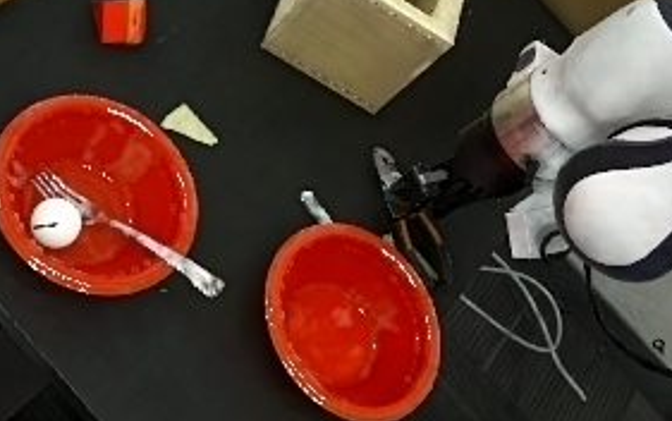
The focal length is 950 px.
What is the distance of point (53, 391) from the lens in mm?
1466

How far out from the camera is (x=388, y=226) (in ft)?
3.085

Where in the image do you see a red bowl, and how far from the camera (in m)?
(345, 336), 0.880 m

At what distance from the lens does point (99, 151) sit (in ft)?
2.634

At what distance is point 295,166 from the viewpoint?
3.068ft

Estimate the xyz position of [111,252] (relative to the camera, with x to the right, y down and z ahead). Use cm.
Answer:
(-18.8, 3.5, 78.6)

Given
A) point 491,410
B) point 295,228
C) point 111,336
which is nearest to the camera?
point 111,336

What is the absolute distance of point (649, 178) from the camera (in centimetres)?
65.1

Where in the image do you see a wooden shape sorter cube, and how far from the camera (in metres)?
[400,13], 0.898 metres

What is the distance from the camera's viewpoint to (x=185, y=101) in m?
0.895

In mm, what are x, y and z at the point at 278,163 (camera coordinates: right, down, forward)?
(-56, -46, 925)

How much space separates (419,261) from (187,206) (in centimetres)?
26.4

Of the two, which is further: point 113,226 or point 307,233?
point 307,233

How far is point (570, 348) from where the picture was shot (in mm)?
2138

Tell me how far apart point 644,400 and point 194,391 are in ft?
5.363

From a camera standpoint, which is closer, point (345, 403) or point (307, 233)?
point (345, 403)

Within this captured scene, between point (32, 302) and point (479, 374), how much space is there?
135.8 cm

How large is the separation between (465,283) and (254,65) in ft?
1.005

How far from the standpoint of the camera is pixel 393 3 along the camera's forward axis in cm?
89.6

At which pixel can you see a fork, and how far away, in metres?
[197, 273], 0.752 metres
